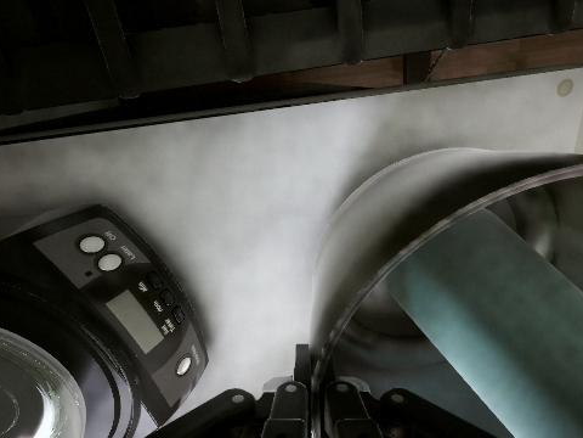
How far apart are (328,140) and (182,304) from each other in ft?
0.462

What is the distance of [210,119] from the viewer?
185 mm

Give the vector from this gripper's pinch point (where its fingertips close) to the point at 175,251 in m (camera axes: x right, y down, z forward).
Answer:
(-0.086, -0.051, 0.053)

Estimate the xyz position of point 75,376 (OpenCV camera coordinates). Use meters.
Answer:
(-0.122, 0.089, 0.189)

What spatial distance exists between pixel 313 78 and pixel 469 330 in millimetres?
1003

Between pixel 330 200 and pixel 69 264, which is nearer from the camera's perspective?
pixel 69 264

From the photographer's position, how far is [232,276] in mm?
226

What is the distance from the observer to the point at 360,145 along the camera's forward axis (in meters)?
0.198

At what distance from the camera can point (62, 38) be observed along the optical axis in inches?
6.41

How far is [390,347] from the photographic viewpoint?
250 millimetres

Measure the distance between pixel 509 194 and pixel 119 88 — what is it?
15.8 cm

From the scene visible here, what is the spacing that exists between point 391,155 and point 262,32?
0.104 m

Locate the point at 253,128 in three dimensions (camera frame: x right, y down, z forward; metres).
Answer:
(-0.022, -0.052, 0.188)

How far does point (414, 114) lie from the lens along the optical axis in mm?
194

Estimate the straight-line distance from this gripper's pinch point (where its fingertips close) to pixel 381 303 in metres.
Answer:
0.091

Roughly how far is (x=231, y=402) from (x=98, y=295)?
0.368 feet

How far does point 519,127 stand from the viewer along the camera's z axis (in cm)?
20.2

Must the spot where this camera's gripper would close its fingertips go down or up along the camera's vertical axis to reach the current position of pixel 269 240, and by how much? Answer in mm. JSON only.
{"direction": "up", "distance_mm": 58}

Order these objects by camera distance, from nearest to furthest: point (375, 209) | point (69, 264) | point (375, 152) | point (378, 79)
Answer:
1. point (375, 209)
2. point (69, 264)
3. point (375, 152)
4. point (378, 79)

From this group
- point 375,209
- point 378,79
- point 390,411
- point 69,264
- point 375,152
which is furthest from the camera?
point 378,79

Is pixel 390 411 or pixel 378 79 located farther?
pixel 378 79

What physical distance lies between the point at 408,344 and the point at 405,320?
0.081 ft

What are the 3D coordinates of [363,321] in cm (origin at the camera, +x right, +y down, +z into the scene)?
(5.4, 7.6, 23.9)

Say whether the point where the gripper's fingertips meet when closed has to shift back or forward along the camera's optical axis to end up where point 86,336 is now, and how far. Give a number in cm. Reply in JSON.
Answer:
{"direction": "forward", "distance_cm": 1.9}

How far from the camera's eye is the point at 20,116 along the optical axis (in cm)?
59.3

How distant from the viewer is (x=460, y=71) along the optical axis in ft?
3.449

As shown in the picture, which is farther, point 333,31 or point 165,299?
point 165,299
